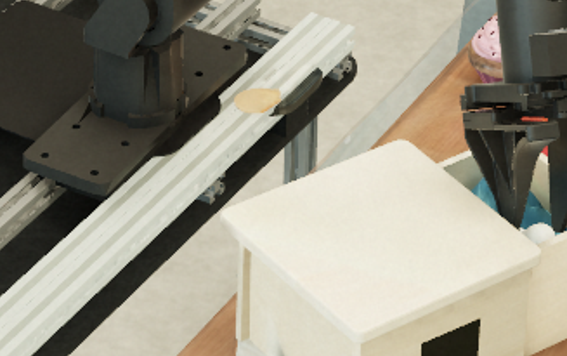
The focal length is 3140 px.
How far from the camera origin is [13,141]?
2.27 meters

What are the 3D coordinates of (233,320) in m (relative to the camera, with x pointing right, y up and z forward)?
(-0.033, -0.093, 2.059)

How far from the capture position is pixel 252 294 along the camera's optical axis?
201.8cm

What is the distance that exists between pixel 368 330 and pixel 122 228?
291 millimetres

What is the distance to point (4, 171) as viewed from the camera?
224.4cm

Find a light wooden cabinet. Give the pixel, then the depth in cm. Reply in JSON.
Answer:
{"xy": [392, 242], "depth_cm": 196.3}

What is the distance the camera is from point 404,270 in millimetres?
1940

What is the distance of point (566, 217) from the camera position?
6.601 ft

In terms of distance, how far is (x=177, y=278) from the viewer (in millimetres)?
3170

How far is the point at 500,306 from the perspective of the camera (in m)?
1.97

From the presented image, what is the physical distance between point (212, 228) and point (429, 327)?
1.31m

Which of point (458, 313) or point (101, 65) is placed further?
point (101, 65)

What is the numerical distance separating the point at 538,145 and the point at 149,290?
1260mm

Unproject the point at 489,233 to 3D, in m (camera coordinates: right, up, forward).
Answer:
(0.130, -0.035, 1.972)

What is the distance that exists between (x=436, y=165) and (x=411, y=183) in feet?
0.08

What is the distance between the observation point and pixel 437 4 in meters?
3.59
